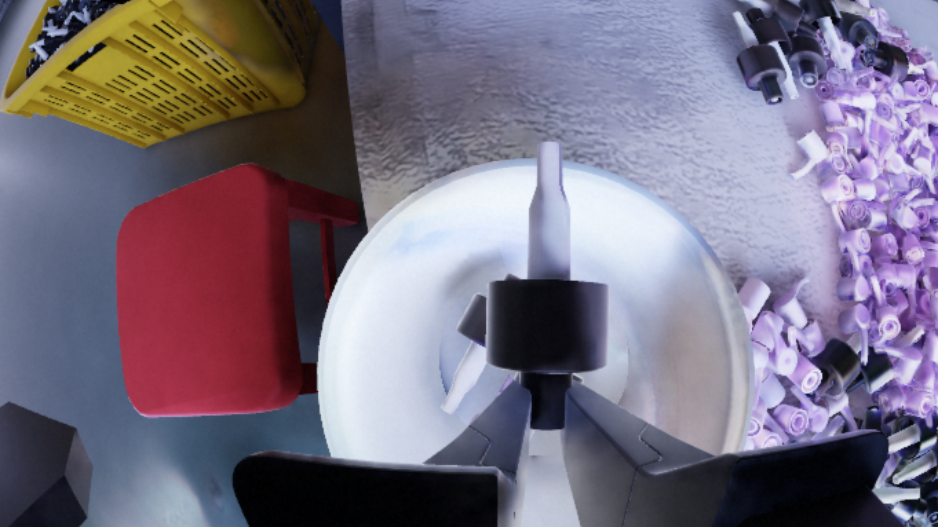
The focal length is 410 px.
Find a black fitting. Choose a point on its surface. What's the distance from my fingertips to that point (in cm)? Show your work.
Where the fingertips would meet: pixel (538, 399), depth ≈ 11.0 cm
Black fitting: pixel (566, 324), depth ≈ 8.8 cm
Ahead = object depth - fingertip depth = 8.8 - 11.0 = -2.2 cm
Right of the fingertips ≈ 0.4 cm
Down from the fingertips ≈ -2.1 cm
Distance = sqrt(ahead^2 + right^2 + down^2) = sqrt((-2.2)^2 + 0.4^2 + (-2.1)^2) = 3.1 cm
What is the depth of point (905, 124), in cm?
18.2
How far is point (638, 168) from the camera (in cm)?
21.3
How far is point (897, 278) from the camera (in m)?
0.189
